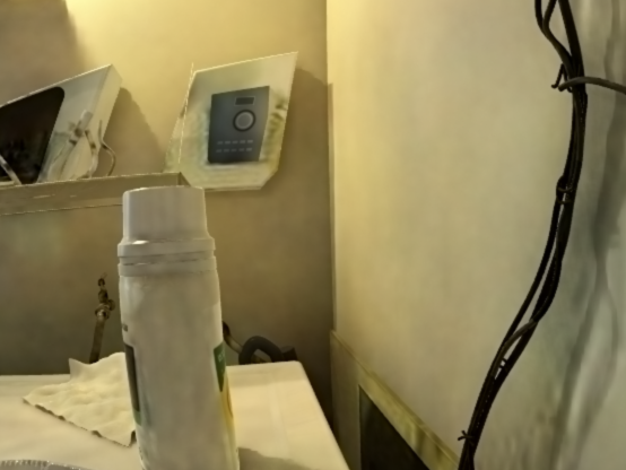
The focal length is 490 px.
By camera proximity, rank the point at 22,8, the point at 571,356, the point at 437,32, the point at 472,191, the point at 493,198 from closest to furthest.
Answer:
the point at 571,356 → the point at 493,198 → the point at 472,191 → the point at 437,32 → the point at 22,8

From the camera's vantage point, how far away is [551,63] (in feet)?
0.868

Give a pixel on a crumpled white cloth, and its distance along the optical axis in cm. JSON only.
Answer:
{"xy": [95, 383], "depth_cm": 57.8}

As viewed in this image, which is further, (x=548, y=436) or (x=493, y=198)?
(x=493, y=198)

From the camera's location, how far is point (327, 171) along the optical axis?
3.276ft

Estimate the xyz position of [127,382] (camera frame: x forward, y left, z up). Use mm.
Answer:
(572, 237, -181)

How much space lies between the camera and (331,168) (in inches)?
38.32

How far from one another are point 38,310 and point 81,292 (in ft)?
0.346

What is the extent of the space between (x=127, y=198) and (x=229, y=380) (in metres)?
0.364

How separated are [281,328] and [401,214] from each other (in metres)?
0.504

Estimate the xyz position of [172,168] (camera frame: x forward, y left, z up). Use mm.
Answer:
(885, 261, 124)

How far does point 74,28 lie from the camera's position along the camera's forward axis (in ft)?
2.947

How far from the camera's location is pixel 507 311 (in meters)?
0.330

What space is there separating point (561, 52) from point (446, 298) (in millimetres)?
270

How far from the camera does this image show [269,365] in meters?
0.677

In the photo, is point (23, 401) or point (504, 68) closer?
point (504, 68)

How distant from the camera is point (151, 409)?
302 millimetres

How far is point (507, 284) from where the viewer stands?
33.0 centimetres

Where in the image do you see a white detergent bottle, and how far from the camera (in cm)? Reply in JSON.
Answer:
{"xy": [173, 310], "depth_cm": 30.8}
